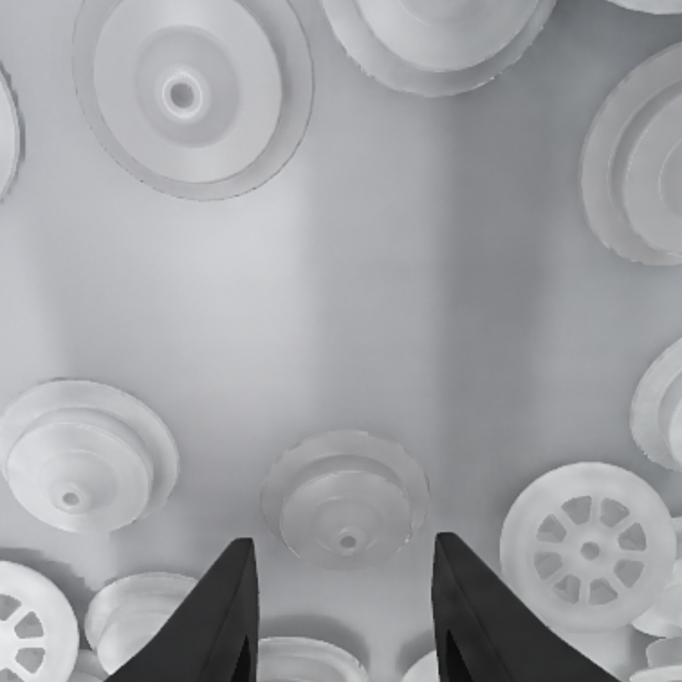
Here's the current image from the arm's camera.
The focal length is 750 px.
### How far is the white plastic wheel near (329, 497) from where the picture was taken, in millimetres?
Roughly 116 millimetres

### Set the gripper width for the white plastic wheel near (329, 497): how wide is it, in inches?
Roughly 1.0 inches

